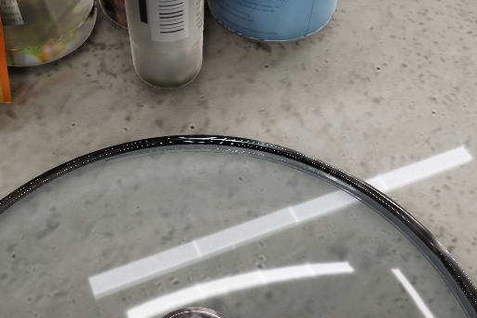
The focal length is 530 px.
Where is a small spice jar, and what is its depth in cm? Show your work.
Position in the image: (162, 16)
Opposite edges: (125, 6), (203, 6)
Apparent size = 203 - 125 = 78 px
Real size ~ 4.0 cm
Depth = focal length * real size / apparent size = 530 * 4.0 / 78 = 27.2 cm
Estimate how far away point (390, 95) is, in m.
0.308
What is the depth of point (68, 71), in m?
0.319
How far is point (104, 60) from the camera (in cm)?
32.4
